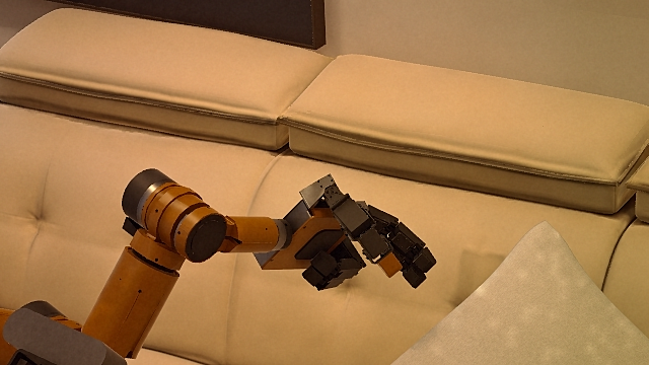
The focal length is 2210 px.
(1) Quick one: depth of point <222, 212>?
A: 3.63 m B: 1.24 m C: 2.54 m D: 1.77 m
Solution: A
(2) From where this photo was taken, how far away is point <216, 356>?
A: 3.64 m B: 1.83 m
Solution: A
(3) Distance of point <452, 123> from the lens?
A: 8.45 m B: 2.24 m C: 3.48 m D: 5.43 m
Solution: C
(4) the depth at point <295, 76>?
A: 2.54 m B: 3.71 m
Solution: B
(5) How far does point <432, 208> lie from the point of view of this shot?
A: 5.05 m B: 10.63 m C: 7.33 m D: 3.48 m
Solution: D
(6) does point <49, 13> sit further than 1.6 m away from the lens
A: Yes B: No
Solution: A
